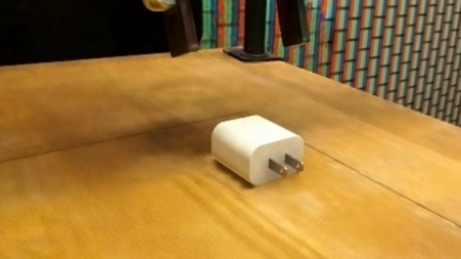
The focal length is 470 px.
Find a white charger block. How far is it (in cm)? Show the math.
Location: (260, 137)
Opposite edges: (213, 129), (297, 170)
Apparent span = √((297 − 213)² + (170 − 129)²) = 93 px
Physical span ≈ 5.9 cm
Depth = focal length × physical span ÷ apparent span = 470 × 5.9 ÷ 93 = 29.8 cm
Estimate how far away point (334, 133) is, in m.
0.373
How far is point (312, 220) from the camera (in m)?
0.254
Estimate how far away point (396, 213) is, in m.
0.268
